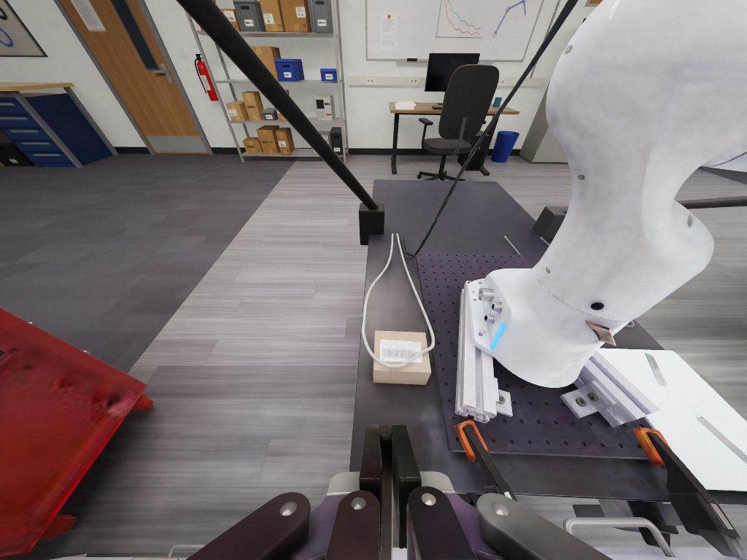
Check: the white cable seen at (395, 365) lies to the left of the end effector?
no
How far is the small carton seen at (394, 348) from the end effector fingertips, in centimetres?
Close to 27.0 centimetres.
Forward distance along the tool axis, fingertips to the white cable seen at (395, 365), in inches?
9.7 inches along the approach axis.
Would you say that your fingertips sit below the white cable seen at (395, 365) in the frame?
Yes.
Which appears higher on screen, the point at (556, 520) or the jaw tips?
The jaw tips are higher in the frame.
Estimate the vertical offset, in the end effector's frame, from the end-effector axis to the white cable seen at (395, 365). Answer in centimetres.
Go 2.2 centimetres down.
